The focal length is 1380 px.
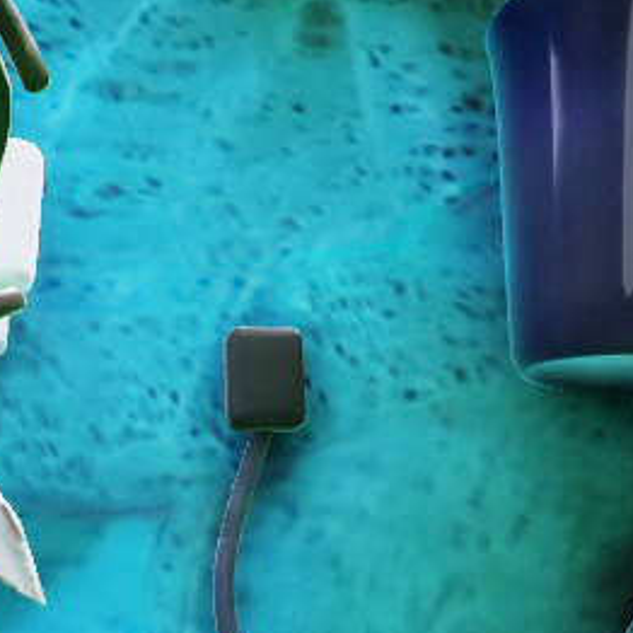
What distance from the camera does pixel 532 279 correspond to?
377mm

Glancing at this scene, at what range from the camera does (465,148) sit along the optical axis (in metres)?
0.439

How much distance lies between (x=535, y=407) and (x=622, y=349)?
0.199 feet

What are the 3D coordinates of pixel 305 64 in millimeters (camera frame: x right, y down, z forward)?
(-4, -77, 436)

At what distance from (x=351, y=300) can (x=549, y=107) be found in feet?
0.259

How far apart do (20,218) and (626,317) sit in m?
0.161

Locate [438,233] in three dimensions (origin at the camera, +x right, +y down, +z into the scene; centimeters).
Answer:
(3.6, -2.5, 42.7)

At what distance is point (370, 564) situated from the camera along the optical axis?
15.13 inches

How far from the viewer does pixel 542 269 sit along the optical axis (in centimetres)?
37.4

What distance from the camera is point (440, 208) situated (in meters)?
0.430

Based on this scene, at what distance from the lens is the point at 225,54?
0.431 meters

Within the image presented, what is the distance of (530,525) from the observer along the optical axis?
40.0 cm

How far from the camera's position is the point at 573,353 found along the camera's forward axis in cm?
36.5

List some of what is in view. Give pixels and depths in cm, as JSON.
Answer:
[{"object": "dark mug", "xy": [610, 279], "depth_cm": 36.0}, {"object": "black cord", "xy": [269, 395], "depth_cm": 38.1}]
